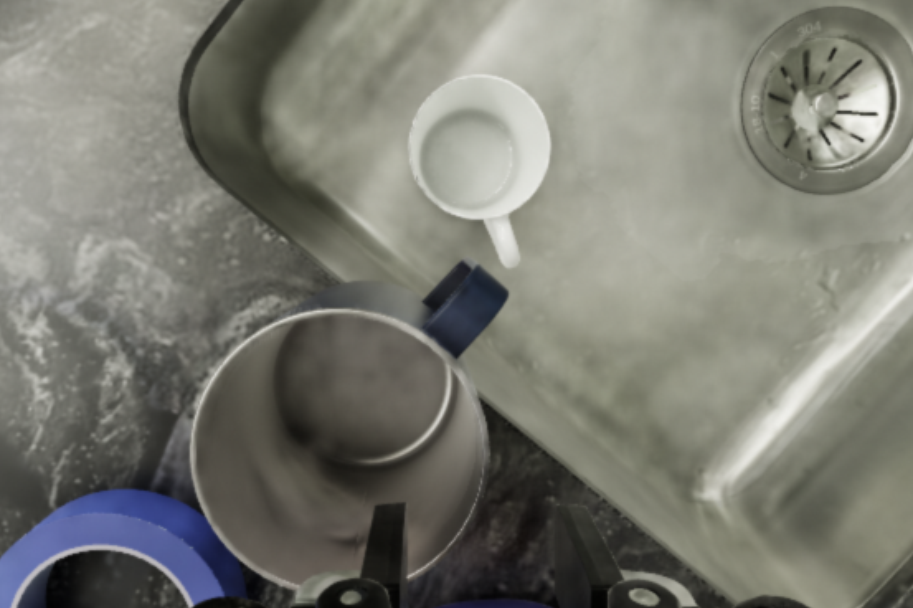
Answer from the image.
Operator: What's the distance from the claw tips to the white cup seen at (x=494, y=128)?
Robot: 0.309 metres
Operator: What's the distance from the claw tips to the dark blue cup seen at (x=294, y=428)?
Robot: 0.152 metres
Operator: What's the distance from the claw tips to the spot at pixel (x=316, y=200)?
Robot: 0.299 metres
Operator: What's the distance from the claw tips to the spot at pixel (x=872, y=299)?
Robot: 0.398 metres
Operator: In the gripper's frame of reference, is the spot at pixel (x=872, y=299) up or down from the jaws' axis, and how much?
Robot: 0.024 metres up
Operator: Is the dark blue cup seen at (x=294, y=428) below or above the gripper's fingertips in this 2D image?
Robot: above
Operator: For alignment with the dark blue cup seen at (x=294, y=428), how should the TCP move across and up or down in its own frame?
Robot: 0.071 metres left, 0.014 metres down
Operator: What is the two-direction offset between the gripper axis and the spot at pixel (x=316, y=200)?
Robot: 0.084 metres left, 0.087 metres up
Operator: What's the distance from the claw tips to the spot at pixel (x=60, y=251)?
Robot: 0.229 metres
